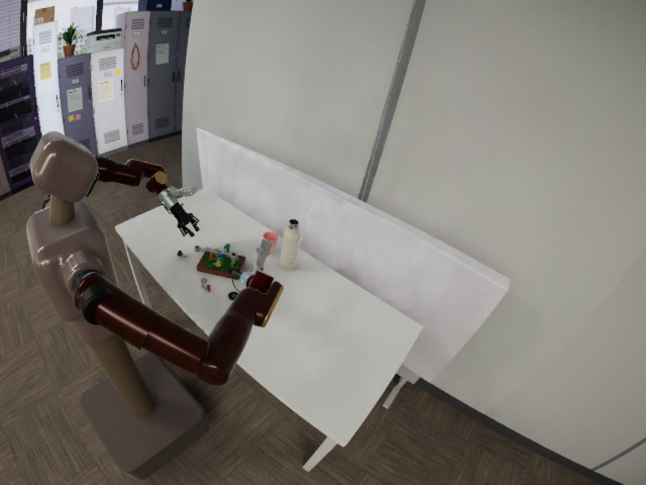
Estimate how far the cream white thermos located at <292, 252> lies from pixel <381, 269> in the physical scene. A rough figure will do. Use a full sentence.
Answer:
Pixel <381, 269> and the cream white thermos located at <292, 252> sit about 38 cm from each other.
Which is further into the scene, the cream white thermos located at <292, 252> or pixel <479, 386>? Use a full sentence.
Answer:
Of the cream white thermos located at <292, 252> and pixel <479, 386>, the more remote from the camera is pixel <479, 386>.
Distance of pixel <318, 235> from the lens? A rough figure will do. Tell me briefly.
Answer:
The image puts pixel <318, 235> at a depth of 138 cm.
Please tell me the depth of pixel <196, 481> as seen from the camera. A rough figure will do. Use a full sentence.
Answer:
From where the picture was taken, pixel <196, 481> is about 104 cm away.
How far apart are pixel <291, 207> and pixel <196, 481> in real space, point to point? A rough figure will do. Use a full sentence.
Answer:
The segment joining pixel <291, 207> and pixel <196, 481> has a length of 145 cm.
